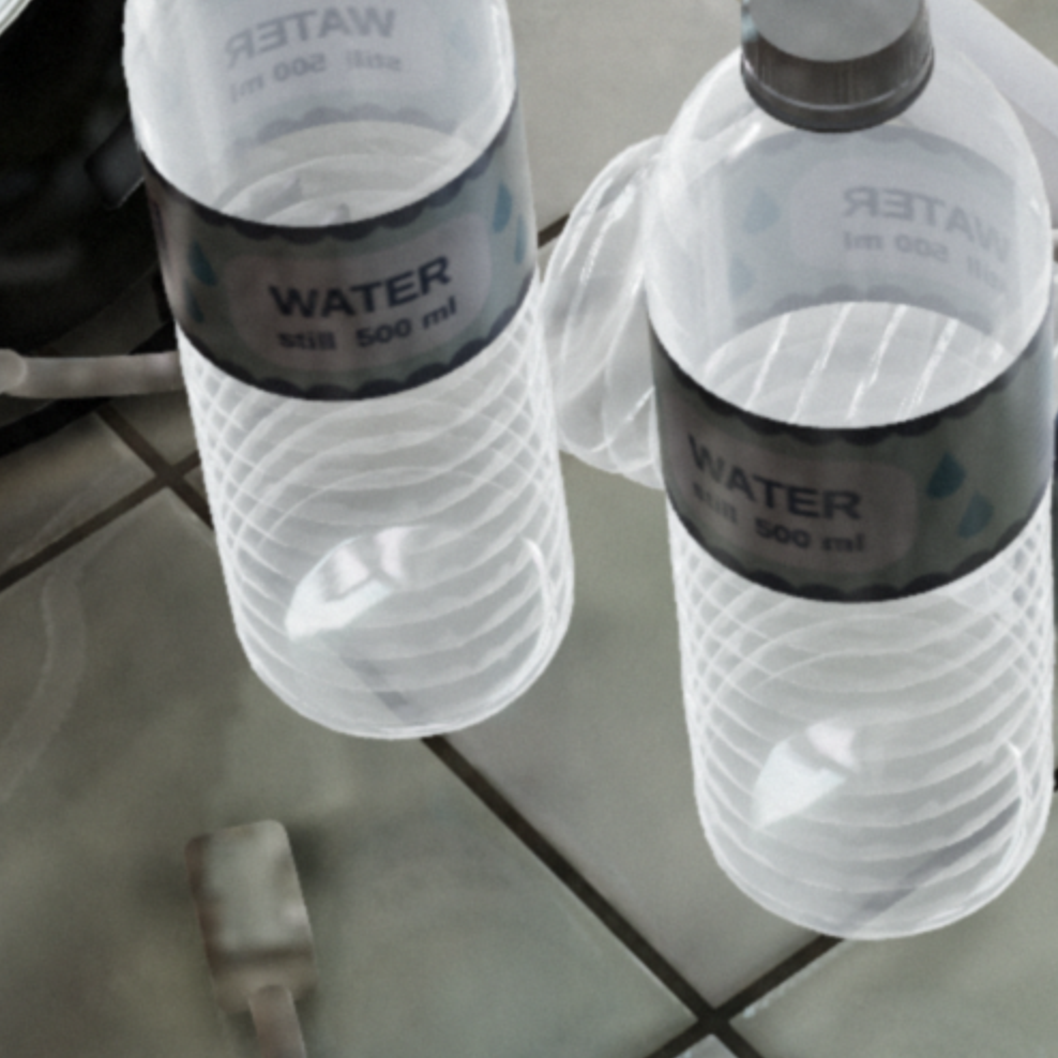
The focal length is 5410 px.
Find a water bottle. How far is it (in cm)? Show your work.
Location: (911, 624)
Edge pixels: (666, 503), (1051, 477)
Span in pixels = sqrt((1051 - 666)^2 + (503 - 477)^2) = 386 px
True span ≈ 5.9 cm
Distance = focal length * true span / span in pixels = 5410 * 5.9 / 386 = 82.7 cm
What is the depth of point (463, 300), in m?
0.86
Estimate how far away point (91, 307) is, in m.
1.01
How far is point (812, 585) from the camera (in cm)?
83.2
